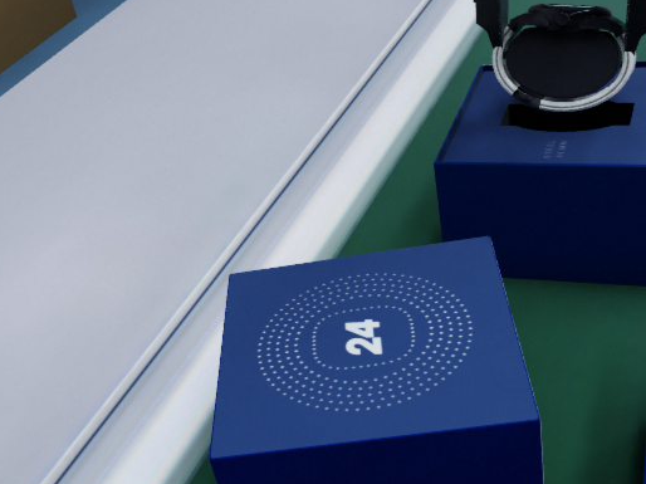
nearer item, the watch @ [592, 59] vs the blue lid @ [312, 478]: The blue lid.
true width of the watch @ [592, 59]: 73 millimetres.
